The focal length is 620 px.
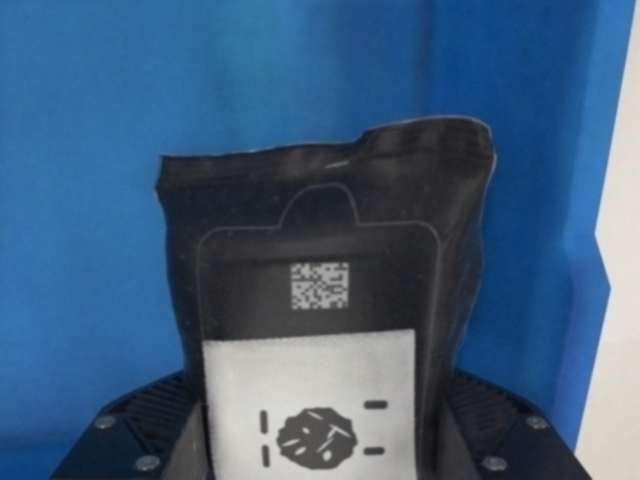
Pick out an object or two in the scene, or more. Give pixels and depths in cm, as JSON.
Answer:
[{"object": "black packet", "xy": [294, 374], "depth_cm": 16.1}]

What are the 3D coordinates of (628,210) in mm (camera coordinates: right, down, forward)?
(126, -12, 254)

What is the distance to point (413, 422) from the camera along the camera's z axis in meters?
0.167

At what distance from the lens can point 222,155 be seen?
0.538 feet

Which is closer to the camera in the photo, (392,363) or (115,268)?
(392,363)

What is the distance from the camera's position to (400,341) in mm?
157

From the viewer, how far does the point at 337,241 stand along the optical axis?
0.487 ft

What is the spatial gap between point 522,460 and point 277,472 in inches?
2.72

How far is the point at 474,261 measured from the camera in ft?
0.535

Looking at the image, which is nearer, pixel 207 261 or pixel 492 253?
pixel 207 261

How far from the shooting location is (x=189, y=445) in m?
0.158

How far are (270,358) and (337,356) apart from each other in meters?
0.017

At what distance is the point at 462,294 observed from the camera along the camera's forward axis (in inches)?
6.41

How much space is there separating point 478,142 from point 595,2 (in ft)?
0.141

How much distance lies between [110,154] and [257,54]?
59 mm

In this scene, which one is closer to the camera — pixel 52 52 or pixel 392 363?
pixel 392 363

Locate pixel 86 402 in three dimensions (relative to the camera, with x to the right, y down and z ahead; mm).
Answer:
(-90, 62, 240)

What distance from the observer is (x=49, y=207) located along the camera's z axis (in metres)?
0.209
